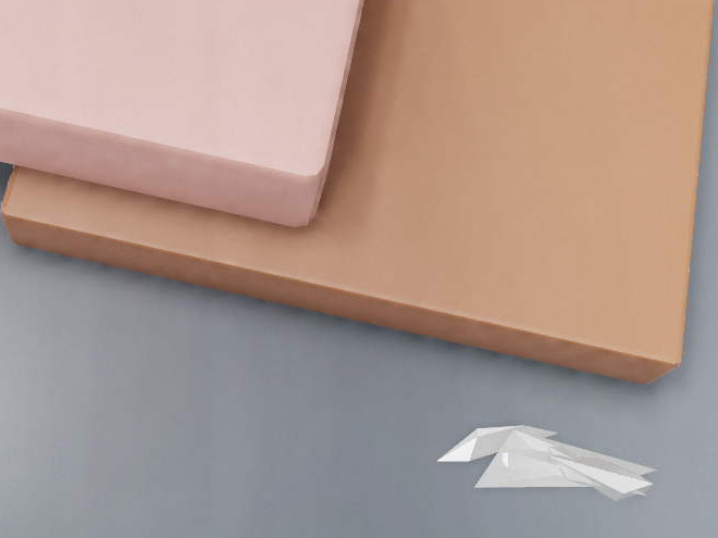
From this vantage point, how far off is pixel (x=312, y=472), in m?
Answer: Approximately 0.278 m.
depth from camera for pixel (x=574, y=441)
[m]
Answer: Roughly 0.290 m from the viewpoint.
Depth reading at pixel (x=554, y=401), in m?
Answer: Estimated at 0.293 m.
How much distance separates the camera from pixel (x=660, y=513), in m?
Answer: I'd say 0.287 m.
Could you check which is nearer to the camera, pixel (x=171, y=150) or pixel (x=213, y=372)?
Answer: Pixel (x=171, y=150) is the nearer one.
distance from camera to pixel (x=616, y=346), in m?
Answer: About 0.276 m from the camera.
